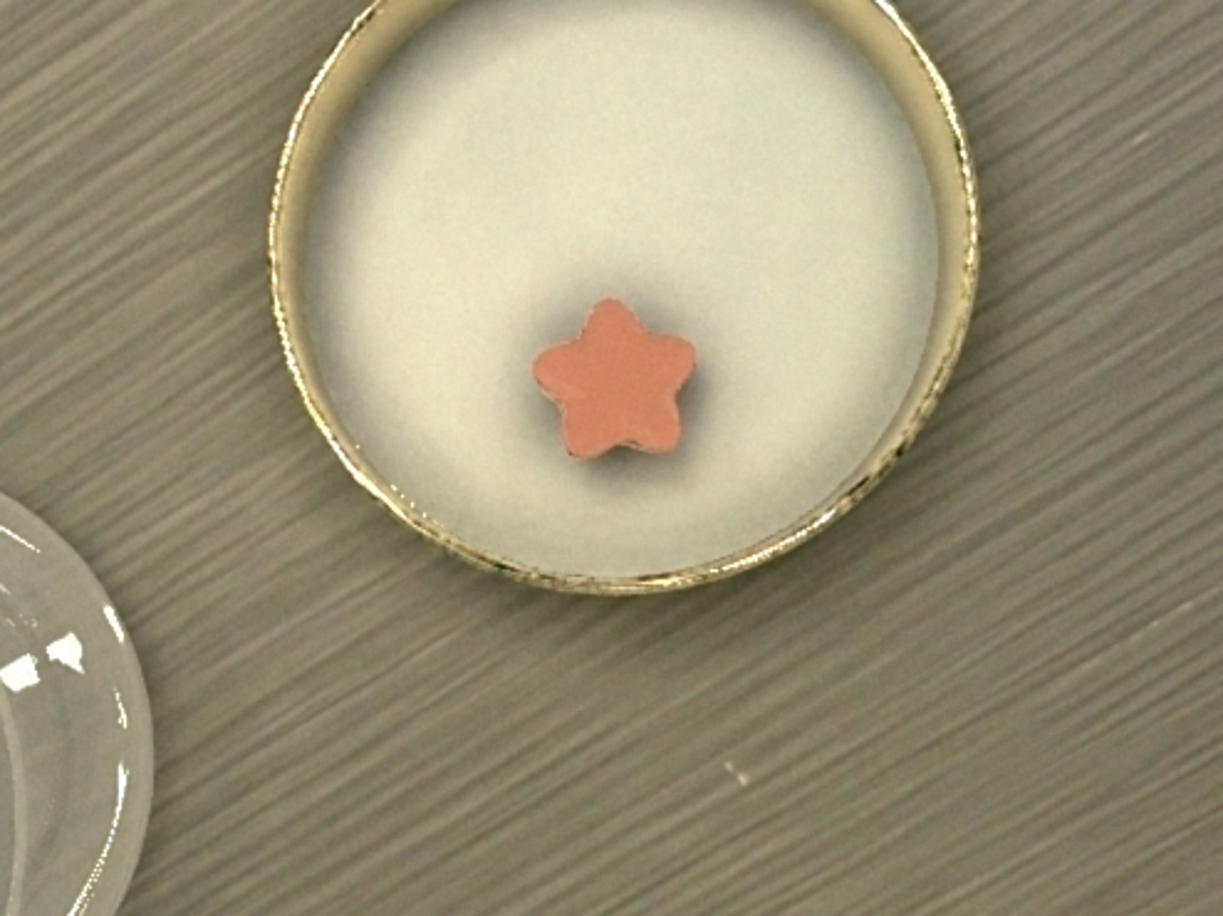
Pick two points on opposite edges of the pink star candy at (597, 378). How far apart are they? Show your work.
Actual size ≈ 1.9 cm
Opposite edges: (537, 384), (692, 369)
Size in the image = √((692 - 537)² + (384 - 369)²) = 156 px
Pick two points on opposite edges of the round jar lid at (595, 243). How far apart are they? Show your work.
Actual size ≈ 8.6 cm
Opposite edges: (267, 243), (979, 243)
Size in the image = 979 - 267 = 712 px
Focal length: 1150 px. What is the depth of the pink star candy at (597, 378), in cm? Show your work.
Distance from the camera = focal length × actual size / size in the image = 1150 × 1.9 / 156 = 14.0 cm
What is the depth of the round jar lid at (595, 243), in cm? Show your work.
Distance from the camera = focal length × actual size / size in the image = 1150 × 8.6 / 712 = 13.9 cm
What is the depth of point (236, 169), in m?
0.158
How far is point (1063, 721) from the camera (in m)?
0.143
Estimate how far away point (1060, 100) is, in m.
0.145
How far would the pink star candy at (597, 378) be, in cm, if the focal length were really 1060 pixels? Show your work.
Distance from the camera = focal length × actual size / size in the image = 1060 × 1.9 / 156 = 12.9 cm
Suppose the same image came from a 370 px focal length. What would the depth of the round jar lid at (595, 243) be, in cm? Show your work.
Distance from the camera = focal length × actual size / size in the image = 370 × 8.6 / 712 = 4.5 cm
